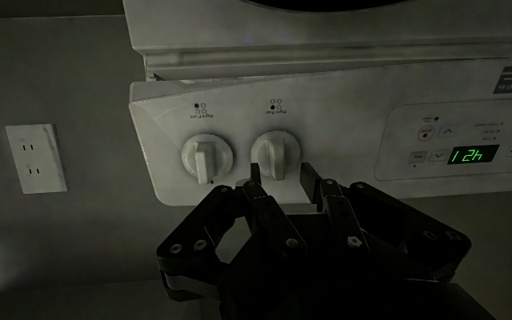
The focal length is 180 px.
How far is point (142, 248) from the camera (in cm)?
34.1
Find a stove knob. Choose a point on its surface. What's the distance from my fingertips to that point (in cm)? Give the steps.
Where the fingertips would meet: at (279, 170), depth ~ 17.4 cm
Stove knob: at (278, 161), depth ~ 17.1 cm
Ahead = object depth - fingertip depth = 17.1 - 17.4 = -0.3 cm
Right of the fingertips ~ -0.1 cm
Down from the fingertips ~ -0.9 cm
Straight-line distance = sqrt(ahead**2 + right**2 + down**2) = sqrt((-0.3)**2 + (-0.1)**2 + (-0.9)**2) = 1.0 cm
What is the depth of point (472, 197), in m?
0.356
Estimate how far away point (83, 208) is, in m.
0.324
